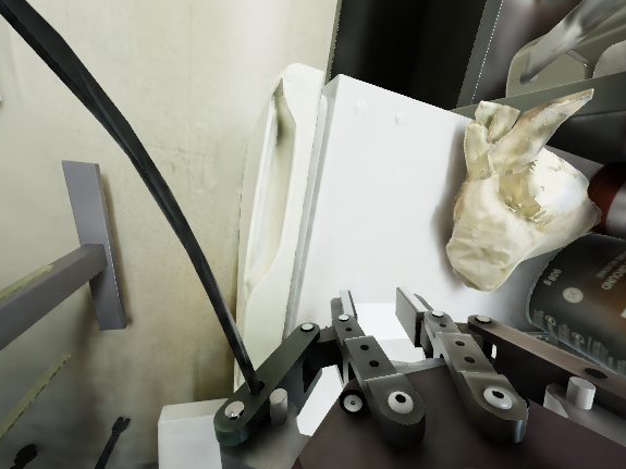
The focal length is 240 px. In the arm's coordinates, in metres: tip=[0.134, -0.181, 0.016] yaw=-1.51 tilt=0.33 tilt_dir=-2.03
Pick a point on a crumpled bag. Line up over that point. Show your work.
Crumpled bag: pixel (520, 204)
Spot straight below the gripper: (338, 261)
Gap right in the picture ≈ 0.135 m
Gap up in the picture ≈ 0.050 m
Picture right, in the arm's axes = (cos(yaw), sin(yaw)) = (cos(-1.51), sin(-1.51)) = (0.061, -0.998)
Picture up, in the arm's axes = (-sin(yaw), cos(yaw)) = (0.998, 0.061)
Move = gap right * picture right + gap up * picture up = 0.135 * (0.061, -0.998) + 0.050 * (0.998, 0.061) = (0.058, -0.132) m
Target = tip + move = (0.134, -0.181) + (0.058, -0.132) = (0.192, -0.313) m
Distance to move = sqrt(0.058^2 + (-0.132)^2) = 0.144 m
Lined up before moving (within 0.02 m)? 0.144 >= 0.02, so no
